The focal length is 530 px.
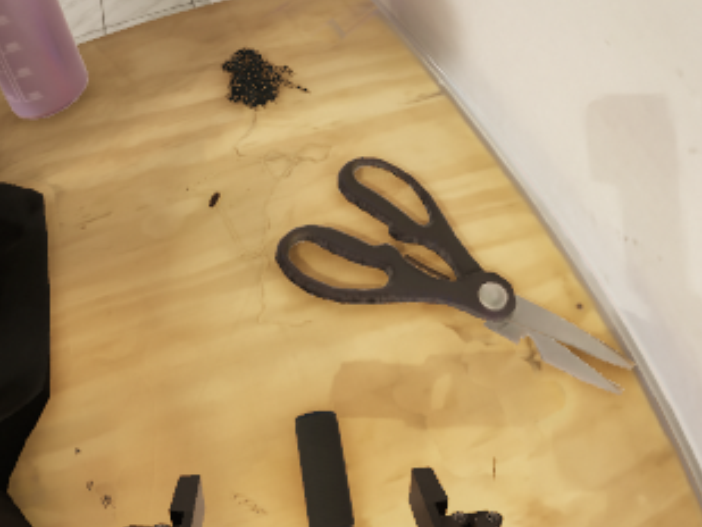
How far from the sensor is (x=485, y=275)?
28.8 centimetres

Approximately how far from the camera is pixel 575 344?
271 millimetres

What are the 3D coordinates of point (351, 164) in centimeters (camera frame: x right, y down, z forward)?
(0.1, -6.1, 32.6)

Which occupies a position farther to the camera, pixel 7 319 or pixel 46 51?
pixel 46 51

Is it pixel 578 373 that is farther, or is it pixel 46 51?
pixel 46 51

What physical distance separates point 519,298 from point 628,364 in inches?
2.89

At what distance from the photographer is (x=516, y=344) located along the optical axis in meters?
0.273

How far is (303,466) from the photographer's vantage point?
22.1 cm

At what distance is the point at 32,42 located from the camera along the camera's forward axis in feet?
1.004

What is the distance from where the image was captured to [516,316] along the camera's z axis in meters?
0.279

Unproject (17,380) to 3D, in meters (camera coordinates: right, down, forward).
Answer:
(-0.172, 0.061, 0.233)

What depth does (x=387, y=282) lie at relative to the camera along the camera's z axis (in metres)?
0.283

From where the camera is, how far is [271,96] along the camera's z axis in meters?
0.369

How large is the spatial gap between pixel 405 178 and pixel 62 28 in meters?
0.273

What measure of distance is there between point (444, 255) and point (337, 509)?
0.150 metres

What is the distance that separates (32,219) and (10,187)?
4.6cm
